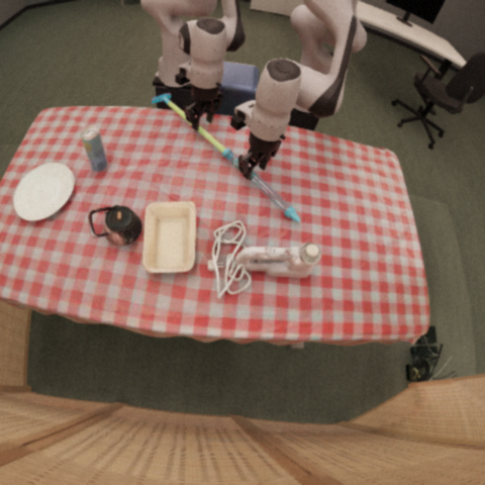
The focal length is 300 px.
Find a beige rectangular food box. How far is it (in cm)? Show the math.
Position in the image: (178, 225)
Endpoints: (143, 236), (195, 236)
Size in pixels = 195 − 143 = 52 px
Actual size ≈ 12.5 cm
Depth = focal length × actual size / size in pixels = 300 × 12.5 / 52 = 72.1 cm
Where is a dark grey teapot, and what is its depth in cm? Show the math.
Position in the image: (125, 233)
Endpoints: (115, 205), (115, 245)
Size in pixels = 245 − 205 = 40 px
Actual size ≈ 9.9 cm
Depth = focal length × actual size / size in pixels = 300 × 9.9 / 40 = 74.2 cm
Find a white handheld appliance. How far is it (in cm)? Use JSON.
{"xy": [296, 263], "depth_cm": 65.5}
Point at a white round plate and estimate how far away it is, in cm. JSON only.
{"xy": [41, 186], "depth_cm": 76.3}
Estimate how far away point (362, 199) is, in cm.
86.4
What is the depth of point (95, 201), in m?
0.77
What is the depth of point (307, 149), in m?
0.93
